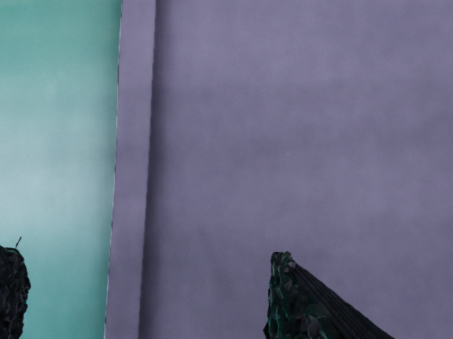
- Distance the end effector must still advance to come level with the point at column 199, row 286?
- 1.9 inches.
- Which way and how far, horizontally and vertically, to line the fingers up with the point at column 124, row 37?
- Left 0.4 inches / up 1.3 inches.
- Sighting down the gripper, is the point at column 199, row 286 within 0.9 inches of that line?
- No.
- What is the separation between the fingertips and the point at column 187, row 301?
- 2.8 inches.
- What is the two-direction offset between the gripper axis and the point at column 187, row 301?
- Right 0.4 inches / down 2.1 inches.
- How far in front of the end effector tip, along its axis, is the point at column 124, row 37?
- 3.3 inches.
